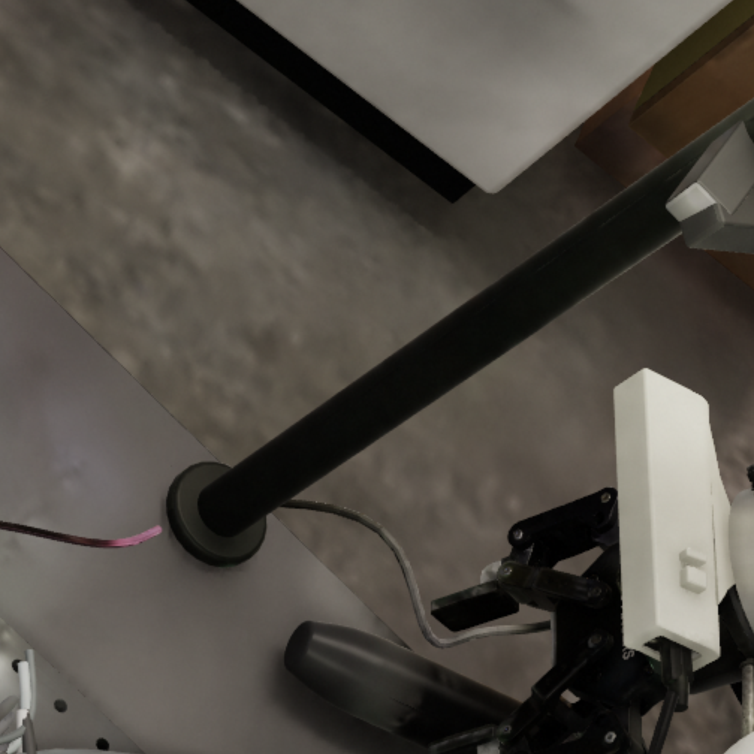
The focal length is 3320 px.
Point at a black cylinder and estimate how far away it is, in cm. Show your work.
Position in the image: (379, 679)
Endpoints: (380, 727), (414, 652)
Size in the image = √((414 - 380)² + (727 - 652)²) = 82 px
Real size ≈ 3.8 cm
Depth = focal length × real size / size in the image = 3320 × 3.8 / 82 = 153.9 cm
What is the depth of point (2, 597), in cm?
147.3
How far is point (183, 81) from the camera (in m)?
2.727
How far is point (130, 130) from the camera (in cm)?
267.5
